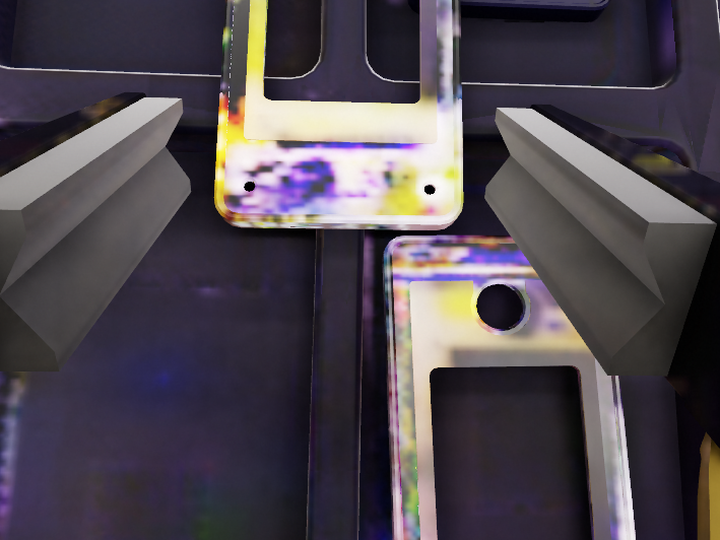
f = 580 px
The z-distance from the camera to the point at <495, 24> is 6.0 inches.
Along the camera's viewing axis, the point at <117, 249> is 3.5 inches out.
Relative to the camera, the point at <616, 117> sits at a depth of 5.4 inches.
The depth of the point at <176, 366> is 5.3 inches.
The camera sees the point at <698, 133> at a depth of 5.4 inches.
The depth of the point at <502, 478> is 5.3 inches.
